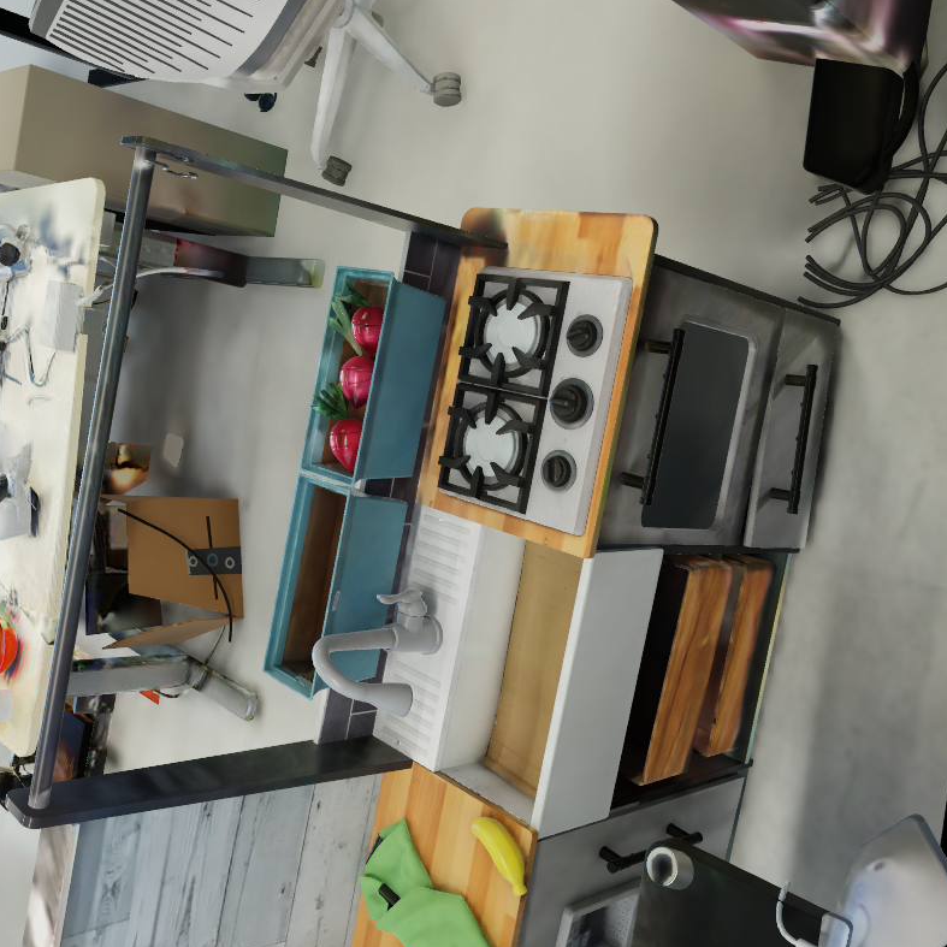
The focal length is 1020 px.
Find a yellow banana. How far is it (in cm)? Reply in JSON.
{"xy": [492, 835], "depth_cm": 118.1}
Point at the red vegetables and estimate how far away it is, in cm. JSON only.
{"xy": [370, 330], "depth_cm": 123.0}
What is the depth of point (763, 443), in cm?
139.7
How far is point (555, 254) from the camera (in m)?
1.23
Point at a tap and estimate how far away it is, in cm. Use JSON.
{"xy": [398, 697], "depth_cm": 115.3}
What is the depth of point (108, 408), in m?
1.00
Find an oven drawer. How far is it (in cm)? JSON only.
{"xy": [805, 362], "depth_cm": 144.6}
